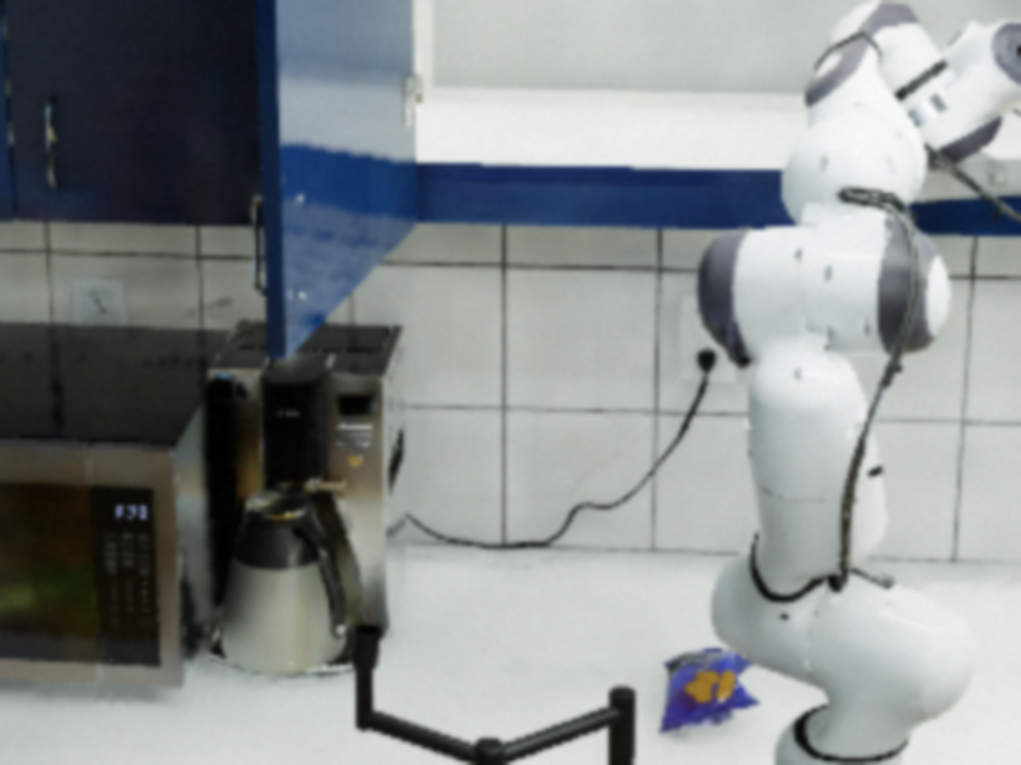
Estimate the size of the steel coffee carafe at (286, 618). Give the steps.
Physical size ≈ 19.2 cm
Edges: (286, 518), (286, 675)
Size in pixels = 675 - 518 = 157 px
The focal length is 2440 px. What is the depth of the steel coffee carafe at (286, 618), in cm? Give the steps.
Depth = focal length · physical size / size in pixels = 2440 · 19.2 / 157 = 298.4 cm
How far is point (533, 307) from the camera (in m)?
3.200
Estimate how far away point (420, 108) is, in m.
2.950
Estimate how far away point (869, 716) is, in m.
2.142
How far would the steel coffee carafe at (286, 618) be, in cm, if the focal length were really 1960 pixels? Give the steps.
Depth = focal length · physical size / size in pixels = 1960 · 19.2 / 157 = 239.7 cm
